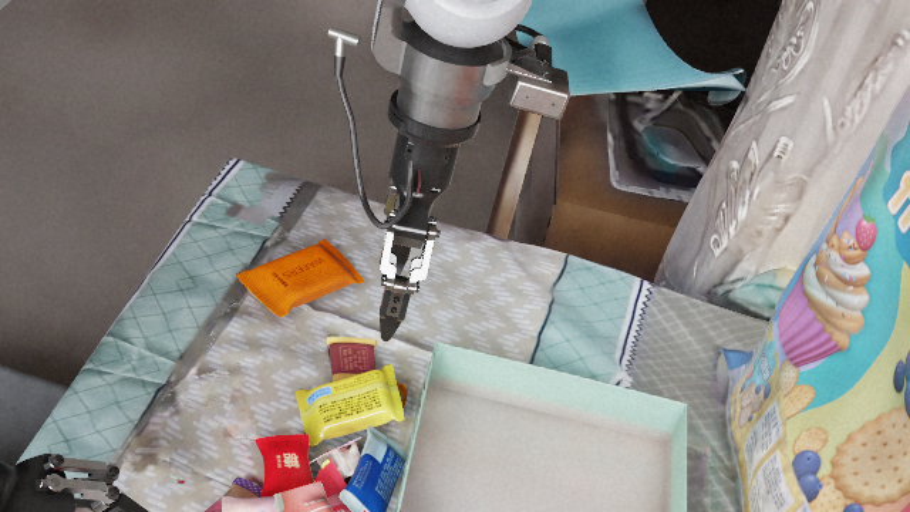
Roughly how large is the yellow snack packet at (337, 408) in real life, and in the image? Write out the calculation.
Real size ≈ 8.3 cm
Edges: (301, 419), (397, 392)
Apparent size = sqrt((397 - 301)^2 + (419 - 392)^2) = 100 px
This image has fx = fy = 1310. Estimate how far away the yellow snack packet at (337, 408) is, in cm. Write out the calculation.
Depth = focal length * real size / apparent size = 1310 * 8.3 / 100 = 108.7 cm
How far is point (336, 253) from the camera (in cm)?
124.6
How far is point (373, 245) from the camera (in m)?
1.286
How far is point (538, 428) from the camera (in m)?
1.128
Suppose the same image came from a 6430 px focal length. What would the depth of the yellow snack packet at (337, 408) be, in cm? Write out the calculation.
Depth = focal length * real size / apparent size = 6430 * 8.3 / 100 = 533.7 cm
